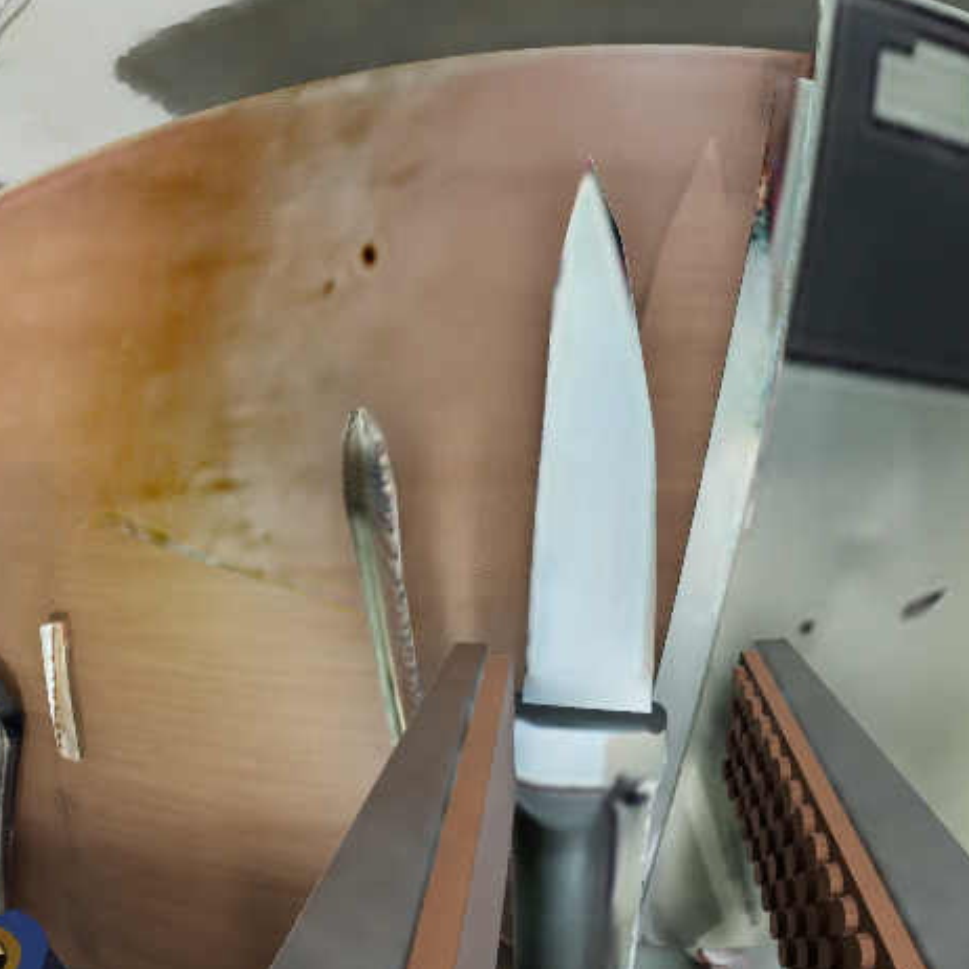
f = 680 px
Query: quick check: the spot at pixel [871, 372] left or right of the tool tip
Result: Right, judging by the image.
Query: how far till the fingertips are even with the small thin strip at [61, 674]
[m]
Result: It's 0.009 metres.
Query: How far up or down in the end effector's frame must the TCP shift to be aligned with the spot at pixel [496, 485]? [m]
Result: For the arm to point straight at the spot at pixel [496, 485], its up/down shift in the gripper frame is 0.029 metres up.
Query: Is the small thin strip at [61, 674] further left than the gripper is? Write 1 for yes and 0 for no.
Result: 1
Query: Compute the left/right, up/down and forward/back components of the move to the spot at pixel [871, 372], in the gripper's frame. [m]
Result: It's 0.032 metres right, 0.045 metres up and 0.007 metres forward in the gripper's frame.
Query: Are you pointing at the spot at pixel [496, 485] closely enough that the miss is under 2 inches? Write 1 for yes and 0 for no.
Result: 1
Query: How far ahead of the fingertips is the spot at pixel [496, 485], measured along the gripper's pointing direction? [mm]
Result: It's 12 millimetres.
